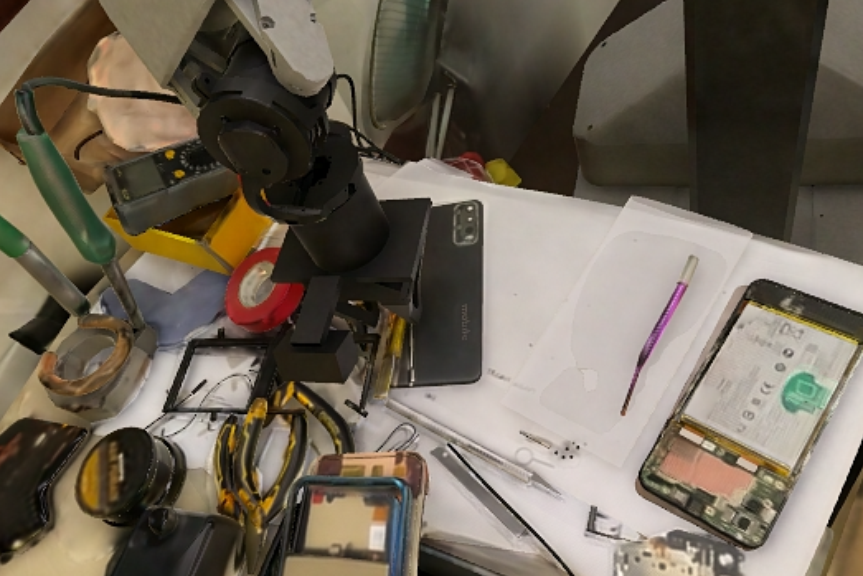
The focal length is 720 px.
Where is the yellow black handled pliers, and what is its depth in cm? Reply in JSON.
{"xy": [330, 418], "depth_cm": 52.9}
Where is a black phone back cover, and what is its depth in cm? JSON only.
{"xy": [457, 238], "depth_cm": 58.6}
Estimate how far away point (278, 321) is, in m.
0.592
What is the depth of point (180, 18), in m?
0.367
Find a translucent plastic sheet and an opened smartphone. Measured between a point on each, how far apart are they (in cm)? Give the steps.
Translucent plastic sheet: at (594, 352), depth ≈ 48.5 cm
Opened smartphone: at (766, 357), depth ≈ 44.8 cm
Offset in the image plane ≈ 9.6 cm
Depth offset = 48.5 − 44.8 = 3.7 cm
Straight-line distance = √(offset in the image plane² + depth offset²) = √(9.6² + 3.7²) = 10.3 cm
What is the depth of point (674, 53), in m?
1.014
